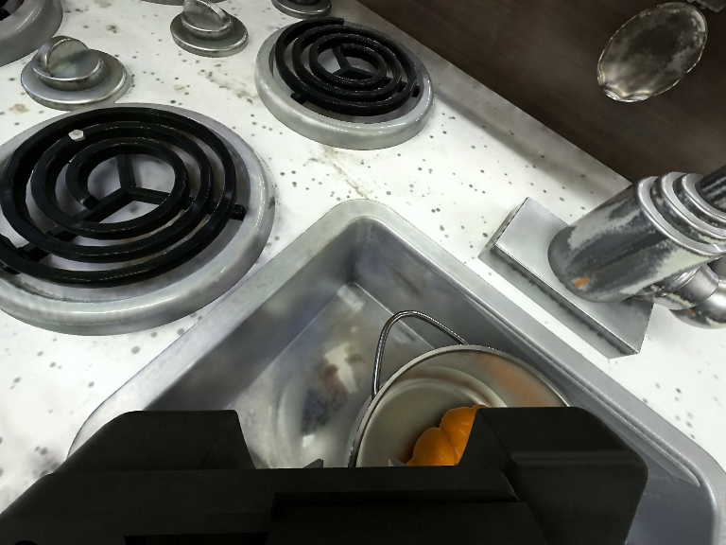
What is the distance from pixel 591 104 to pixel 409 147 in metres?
0.144

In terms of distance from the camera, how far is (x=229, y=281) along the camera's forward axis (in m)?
0.135

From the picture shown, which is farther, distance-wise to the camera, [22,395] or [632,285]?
[632,285]

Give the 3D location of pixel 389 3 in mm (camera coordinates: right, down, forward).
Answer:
(24, -243, 257)

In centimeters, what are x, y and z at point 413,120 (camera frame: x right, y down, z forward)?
(3.5, -10.5, 19.7)

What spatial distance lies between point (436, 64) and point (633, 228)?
0.713ft

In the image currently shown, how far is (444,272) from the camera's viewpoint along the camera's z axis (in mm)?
161

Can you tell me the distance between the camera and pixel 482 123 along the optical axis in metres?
0.227

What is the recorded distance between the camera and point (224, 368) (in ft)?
0.467

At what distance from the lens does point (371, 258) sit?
0.194 meters

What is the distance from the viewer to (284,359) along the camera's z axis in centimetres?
19.2

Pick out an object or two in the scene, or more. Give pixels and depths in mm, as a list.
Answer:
- hob knob (81, 73): 163 mm
- hanging utensil (666, 60): 146 mm

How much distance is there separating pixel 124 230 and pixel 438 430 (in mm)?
197

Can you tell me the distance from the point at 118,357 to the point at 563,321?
0.220m

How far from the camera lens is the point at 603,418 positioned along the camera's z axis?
0.505 feet

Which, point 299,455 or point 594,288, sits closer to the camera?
point 594,288

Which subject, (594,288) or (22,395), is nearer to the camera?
(22,395)

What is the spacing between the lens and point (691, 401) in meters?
0.157
